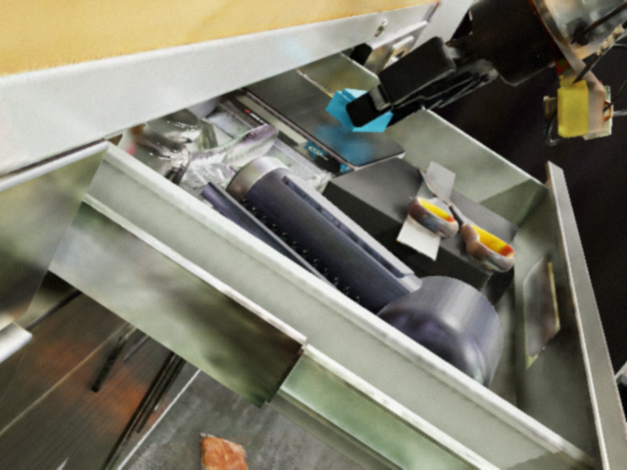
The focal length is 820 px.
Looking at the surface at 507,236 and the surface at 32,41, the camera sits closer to the surface at 32,41.
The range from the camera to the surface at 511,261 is 53.1 cm.
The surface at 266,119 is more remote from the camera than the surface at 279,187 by 18.1 cm.
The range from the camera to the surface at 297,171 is 59.8 cm.
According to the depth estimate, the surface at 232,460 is 157.6 cm from the camera.
